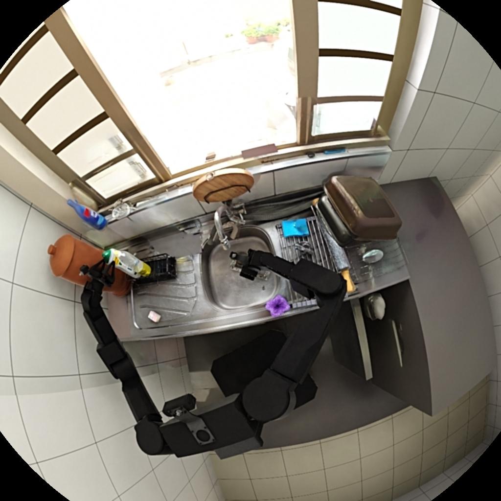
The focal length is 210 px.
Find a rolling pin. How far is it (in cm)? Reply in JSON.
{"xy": [340, 267], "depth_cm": 75.6}
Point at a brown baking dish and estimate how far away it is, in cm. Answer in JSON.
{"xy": [371, 203], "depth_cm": 70.9}
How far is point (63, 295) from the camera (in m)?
0.66
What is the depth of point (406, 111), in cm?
53.7
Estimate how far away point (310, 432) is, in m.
1.25
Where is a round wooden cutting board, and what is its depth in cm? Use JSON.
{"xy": [216, 178], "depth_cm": 66.3}
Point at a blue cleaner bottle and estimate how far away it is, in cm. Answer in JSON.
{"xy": [101, 222], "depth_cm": 78.9}
